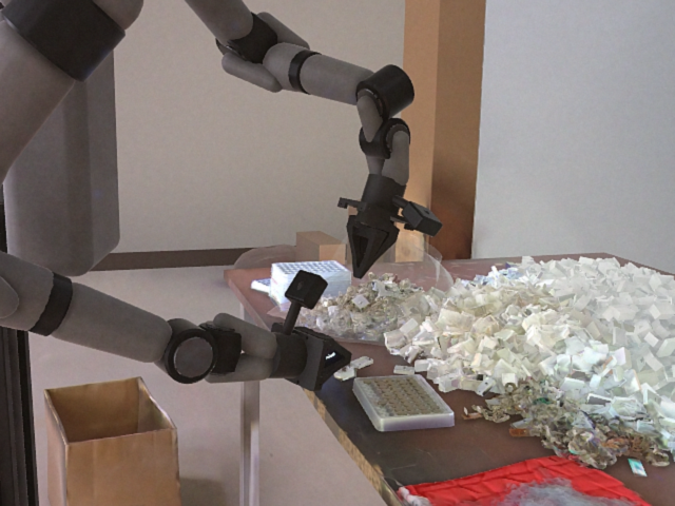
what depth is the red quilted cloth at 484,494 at approx. 28.0 inches
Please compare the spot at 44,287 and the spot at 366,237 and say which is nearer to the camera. the spot at 44,287
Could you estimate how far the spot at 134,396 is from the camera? approx. 82.2 inches
